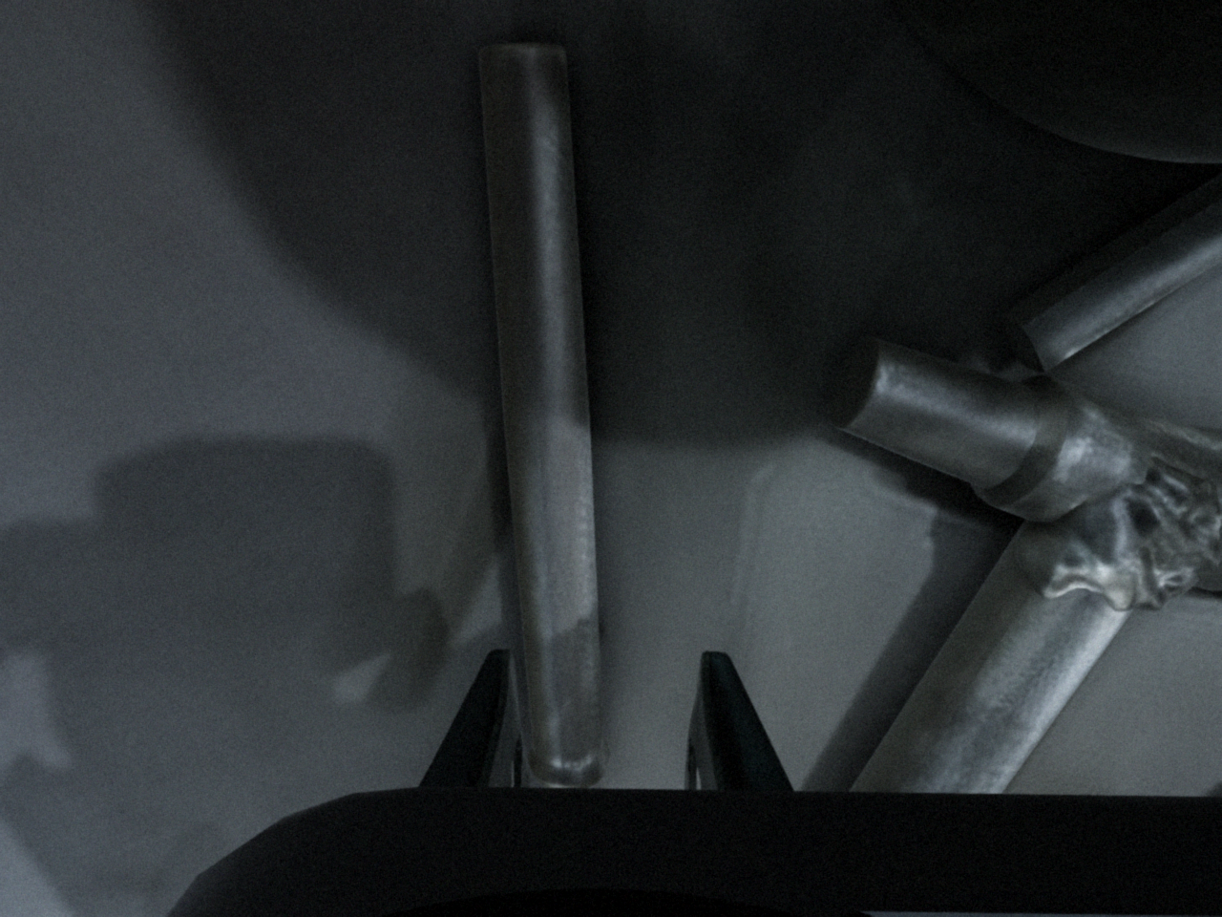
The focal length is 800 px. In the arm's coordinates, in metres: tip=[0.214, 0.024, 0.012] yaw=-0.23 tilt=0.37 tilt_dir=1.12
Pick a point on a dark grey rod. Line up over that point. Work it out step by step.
Dark grey rod: pixel (1196, 245)
Spot straight below the gripper: (591, 592)
Error right in the picture ≈ 0.105 m
Error up in the picture ≈ 0.061 m
Picture right, in the arm's axes = (cos(yaw), sin(yaw)) = (cos(-0.23), sin(-0.23)) = (0.974, -0.228)
Picture up, in the arm's axes = (-sin(yaw), cos(yaw)) = (0.228, 0.974)
Move = error right × picture right + error up × picture up = 0.105 × (0.974, -0.228) + 0.061 × (0.228, 0.974) = (0.116, 0.035) m
Goal = tip + move = (0.214, 0.024) + (0.116, 0.035) = (0.330, 0.059) m
Distance to move = √(0.116² + 0.035²) = 0.121 m
Lined up before moving (within 0.02 m)? 0.121 ≥ 0.02, so no
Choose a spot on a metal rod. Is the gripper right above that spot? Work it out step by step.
Metal rod: pixel (558, 361)
Spot straight below the gripper: (591, 592)
Error right in the picture ≈ -0.005 m
Error up in the picture ≈ 0.045 m
Picture right, in the arm's axes = (cos(yaw), sin(yaw)) = (cos(-0.23), sin(-0.23)) = (0.974, -0.228)
Picture up, in the arm's axes = (-sin(yaw), cos(yaw)) = (0.228, 0.974)
Move = error right × picture right + error up × picture up = -0.005 × (0.974, -0.228) + 0.045 × (0.228, 0.974) = (0.005, 0.045) m
Goal = tip + move = (0.214, 0.024) + (0.005, 0.045) = (0.219, 0.069) m
Distance to move = √(0.005² + 0.045²) = 0.045 m
Lined up (within 0.02 m)? 0.045 ≥ 0.02, so no
